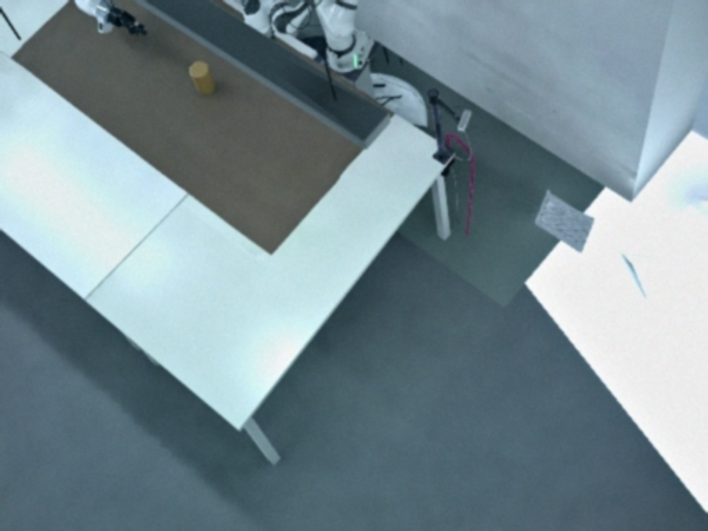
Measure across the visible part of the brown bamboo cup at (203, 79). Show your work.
True span ~ 15.1 cm
Edges: (196, 62), (209, 93)
Span in the image = sqrt((209 - 196)**2 + (93 - 62)**2) = 34 px
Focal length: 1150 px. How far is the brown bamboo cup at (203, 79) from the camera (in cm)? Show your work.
Distance = focal length * true span / span in the image = 1150 * 15.1 / 34 = 510.7 cm
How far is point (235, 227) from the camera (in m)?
4.661
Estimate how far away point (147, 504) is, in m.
5.003
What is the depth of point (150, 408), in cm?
518.5
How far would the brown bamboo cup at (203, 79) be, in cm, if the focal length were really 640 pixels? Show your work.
Distance = focal length * true span / span in the image = 640 * 15.1 / 34 = 284.2 cm
